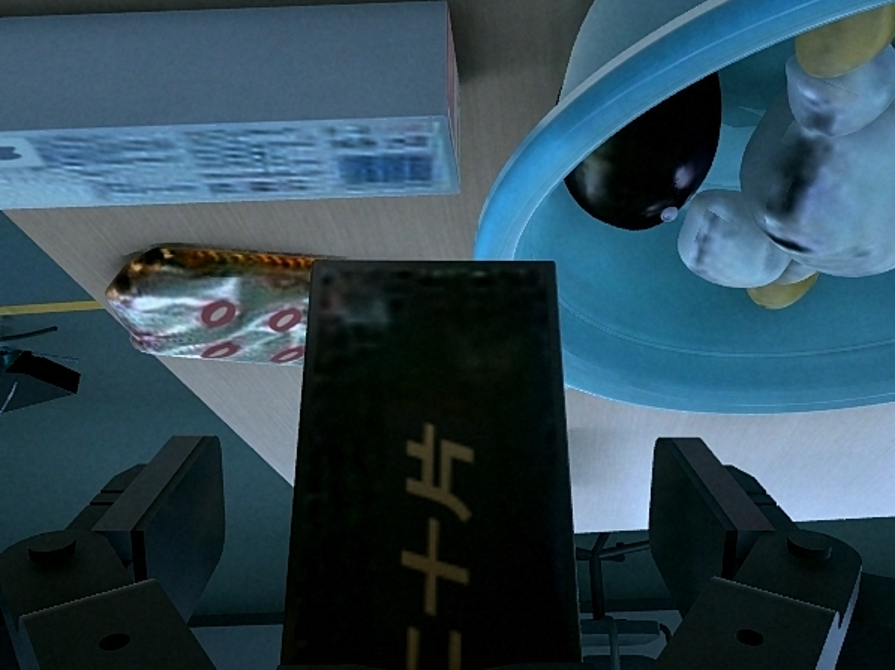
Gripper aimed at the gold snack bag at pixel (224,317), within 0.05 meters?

No.

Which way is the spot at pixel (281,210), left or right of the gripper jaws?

left

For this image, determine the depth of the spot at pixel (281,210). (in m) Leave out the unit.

0.382

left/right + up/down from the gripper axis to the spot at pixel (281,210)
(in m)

0.071 to the left, 0.022 up

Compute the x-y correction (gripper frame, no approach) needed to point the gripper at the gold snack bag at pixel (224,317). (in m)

0.106 to the left, 0.032 down

